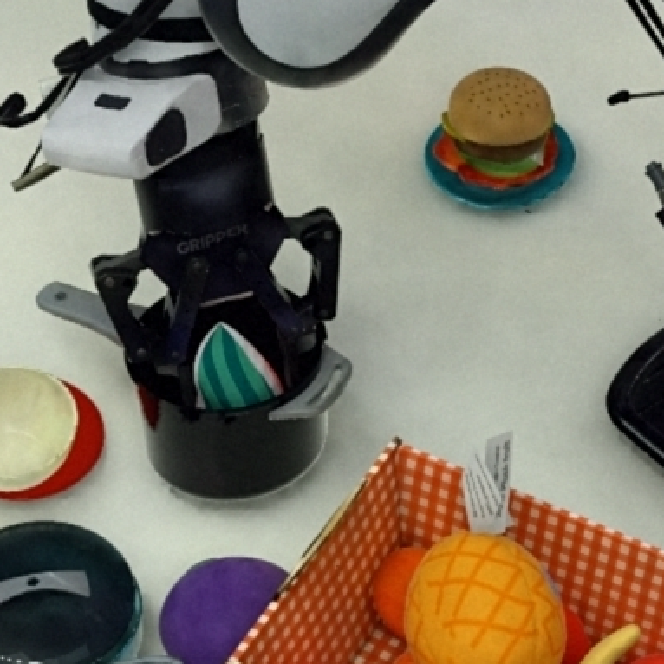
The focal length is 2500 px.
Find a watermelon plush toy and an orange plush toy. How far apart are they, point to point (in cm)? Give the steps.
Watermelon plush toy: pixel (215, 380), depth: about 138.7 cm
Orange plush toy: pixel (474, 621), depth: about 126.8 cm
Gap in the image plane: about 19.2 cm
Depth gap = 138.7 - 126.8 = 11.9 cm
Total distance = sqrt(gap in the image plane^2 + depth gap^2) = sqrt(19.2^2 + 11.9^2) = 22.6 cm
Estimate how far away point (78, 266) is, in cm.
158.9
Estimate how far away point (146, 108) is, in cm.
127.4
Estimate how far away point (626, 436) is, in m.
1.47
